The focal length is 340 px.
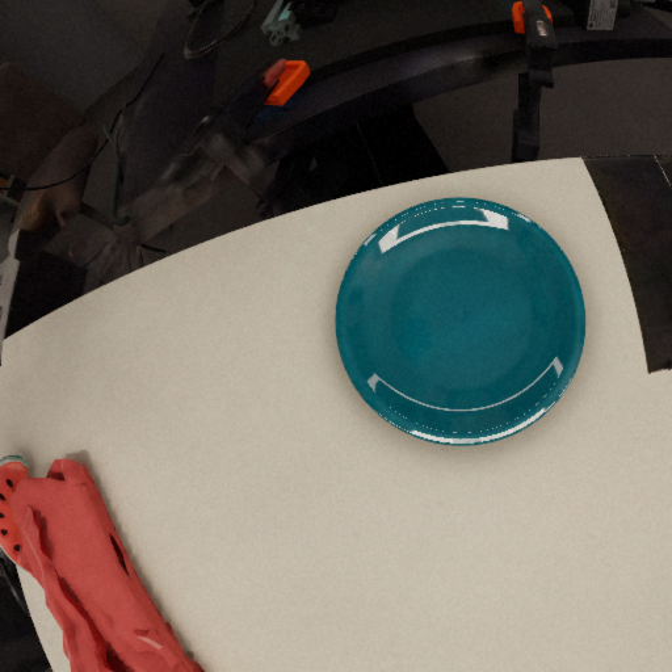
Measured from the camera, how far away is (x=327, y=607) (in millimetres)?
121

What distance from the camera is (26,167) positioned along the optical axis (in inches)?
36.54

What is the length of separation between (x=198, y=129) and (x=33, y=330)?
0.925 feet

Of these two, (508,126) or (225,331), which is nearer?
(225,331)

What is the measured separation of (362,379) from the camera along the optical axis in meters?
0.127

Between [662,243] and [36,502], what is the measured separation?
418 millimetres

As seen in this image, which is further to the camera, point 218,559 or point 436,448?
point 218,559

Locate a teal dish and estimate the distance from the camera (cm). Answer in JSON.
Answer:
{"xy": [470, 347], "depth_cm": 12.3}

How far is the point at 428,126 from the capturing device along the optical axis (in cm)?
102.1

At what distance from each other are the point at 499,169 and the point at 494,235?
40 millimetres

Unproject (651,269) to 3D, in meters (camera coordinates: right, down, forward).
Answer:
(0.137, -0.029, 0.102)

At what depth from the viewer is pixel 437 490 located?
11.9cm

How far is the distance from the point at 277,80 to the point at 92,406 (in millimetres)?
261

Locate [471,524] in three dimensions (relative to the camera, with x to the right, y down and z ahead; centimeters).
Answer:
(5.2, 7.3, 11.1)

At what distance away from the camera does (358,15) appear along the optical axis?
7.61 inches

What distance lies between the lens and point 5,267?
4.169ft

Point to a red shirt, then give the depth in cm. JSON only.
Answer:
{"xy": [80, 546], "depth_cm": 15.0}

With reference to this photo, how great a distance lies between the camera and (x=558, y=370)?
10.4 cm

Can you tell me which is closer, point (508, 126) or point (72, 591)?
point (72, 591)
